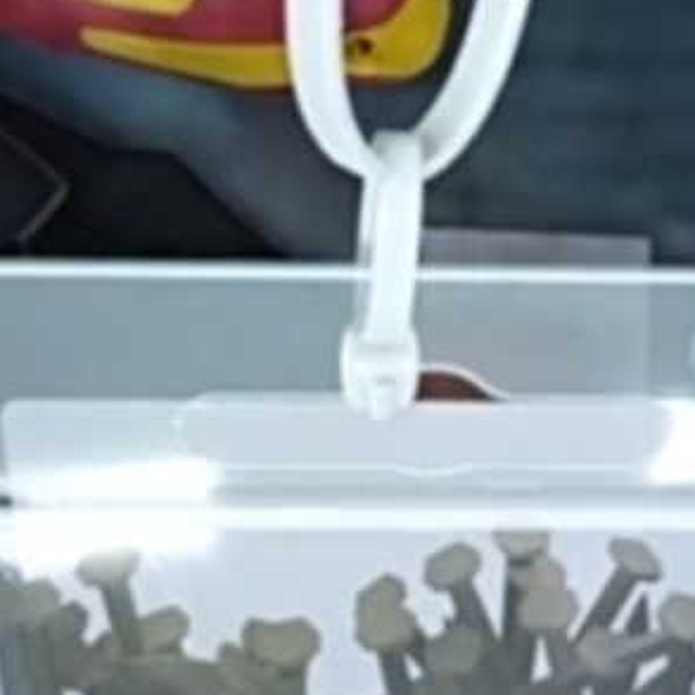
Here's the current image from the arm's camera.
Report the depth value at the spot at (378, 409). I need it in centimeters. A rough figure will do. 7 cm
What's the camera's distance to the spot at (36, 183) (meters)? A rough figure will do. 0.20 m
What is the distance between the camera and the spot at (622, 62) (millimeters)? 220 mm
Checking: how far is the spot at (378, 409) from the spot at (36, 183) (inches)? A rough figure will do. 6 in
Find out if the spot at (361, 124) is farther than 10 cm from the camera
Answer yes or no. yes
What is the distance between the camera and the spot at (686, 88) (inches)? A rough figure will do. 9 in
